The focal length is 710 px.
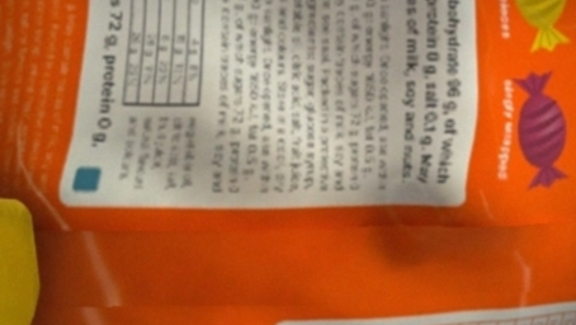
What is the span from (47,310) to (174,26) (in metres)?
0.048

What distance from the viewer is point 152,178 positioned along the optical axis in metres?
0.107

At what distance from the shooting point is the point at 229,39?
0.359 ft

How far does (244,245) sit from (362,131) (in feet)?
0.083

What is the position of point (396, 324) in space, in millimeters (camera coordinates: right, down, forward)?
(18, 26, 114)

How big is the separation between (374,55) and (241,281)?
0.041 metres

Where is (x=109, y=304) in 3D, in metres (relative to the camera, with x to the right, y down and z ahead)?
(-0.027, 0.022, 0.108)

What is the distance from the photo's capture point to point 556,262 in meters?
0.117

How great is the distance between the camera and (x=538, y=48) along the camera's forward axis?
0.114 m

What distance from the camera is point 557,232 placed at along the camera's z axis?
0.380 ft

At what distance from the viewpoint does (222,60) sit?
0.355 feet

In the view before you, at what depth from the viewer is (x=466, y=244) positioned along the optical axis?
11.1 cm

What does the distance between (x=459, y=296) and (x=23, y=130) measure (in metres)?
0.073

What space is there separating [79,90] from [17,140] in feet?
0.038

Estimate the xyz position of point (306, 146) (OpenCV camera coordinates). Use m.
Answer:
(0.003, -0.002, 0.109)

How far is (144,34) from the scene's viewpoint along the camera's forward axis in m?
0.107

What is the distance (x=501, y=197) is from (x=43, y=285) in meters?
0.071

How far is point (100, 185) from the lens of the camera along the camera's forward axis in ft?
0.343
